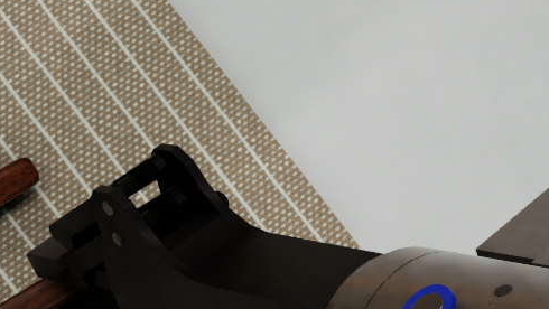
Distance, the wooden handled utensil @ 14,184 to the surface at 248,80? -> Estimated: 0.093 m.
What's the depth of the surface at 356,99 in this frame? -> Looks like 0.642 m.
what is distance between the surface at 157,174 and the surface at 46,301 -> It's about 0.070 m.
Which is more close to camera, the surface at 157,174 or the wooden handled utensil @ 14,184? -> The surface at 157,174 is nearer.
